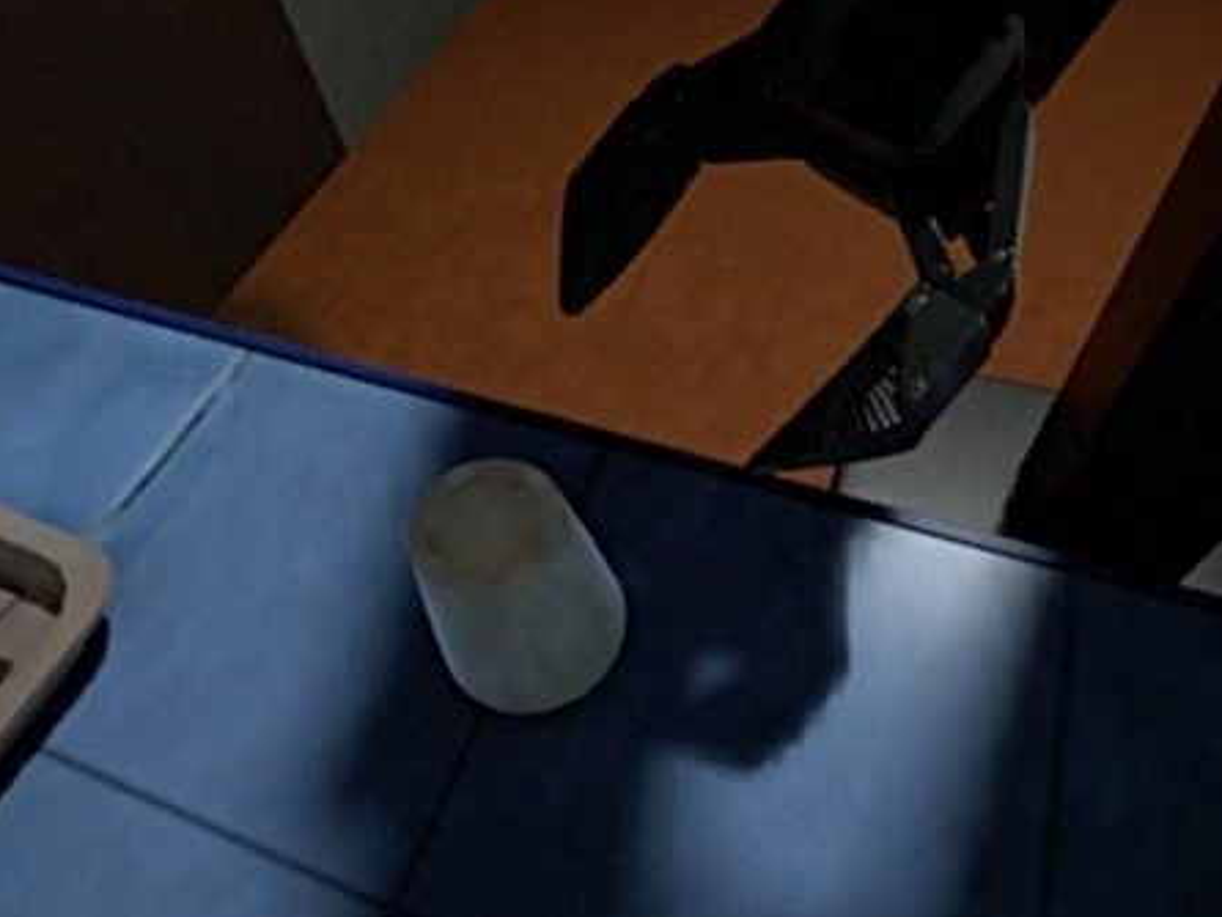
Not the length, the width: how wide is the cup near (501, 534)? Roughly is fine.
6 cm

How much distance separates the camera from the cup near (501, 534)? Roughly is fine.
Maybe 26 cm.

